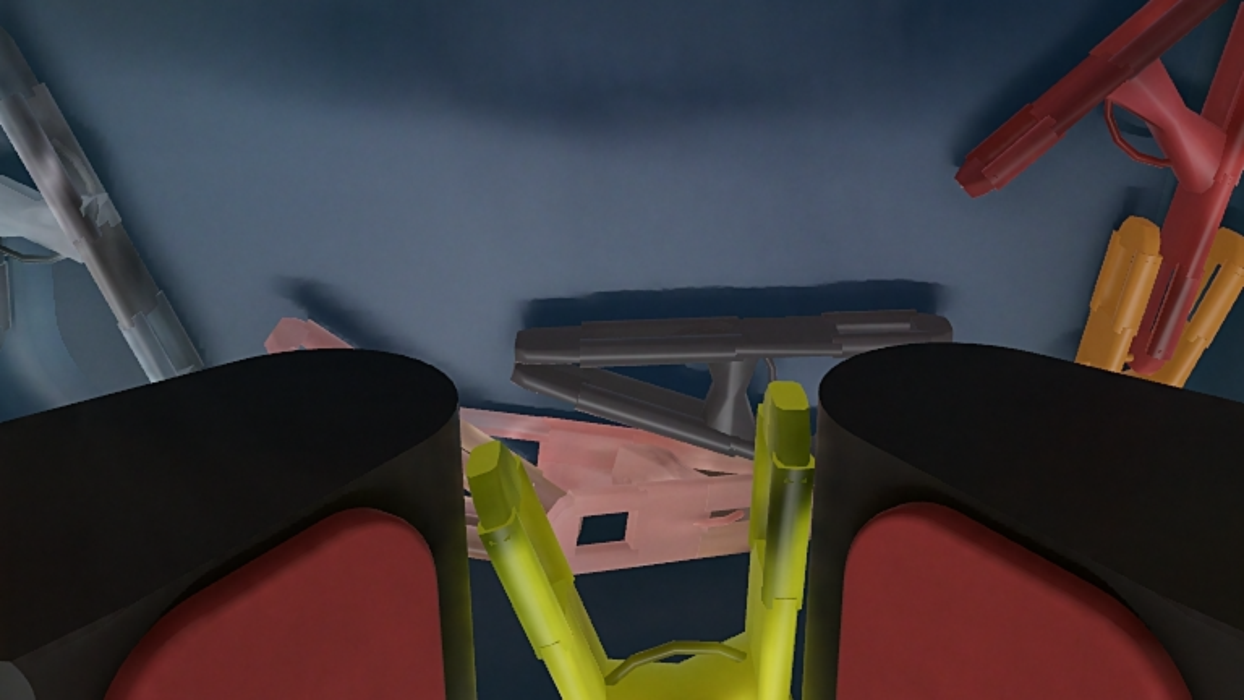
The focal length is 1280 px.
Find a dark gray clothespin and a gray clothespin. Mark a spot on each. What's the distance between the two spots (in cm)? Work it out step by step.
Dark gray clothespin: pixel (533, 370), depth ≈ 21.2 cm
Gray clothespin: pixel (47, 217), depth ≈ 20.1 cm
Offset across the image ≈ 7.9 cm
Depth offset = 21.2 - 20.1 = 1.1 cm
Total distance = sqrt(offset across the image^2 + depth offset^2) = sqrt(7.9^2 + 1.1^2) = 8.0 cm
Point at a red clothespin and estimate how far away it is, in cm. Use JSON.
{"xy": [1194, 164], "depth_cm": 19.7}
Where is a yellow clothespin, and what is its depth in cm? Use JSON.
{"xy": [530, 582], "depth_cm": 11.5}
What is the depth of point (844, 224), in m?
0.214
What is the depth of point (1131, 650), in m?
0.078
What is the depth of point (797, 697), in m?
0.208
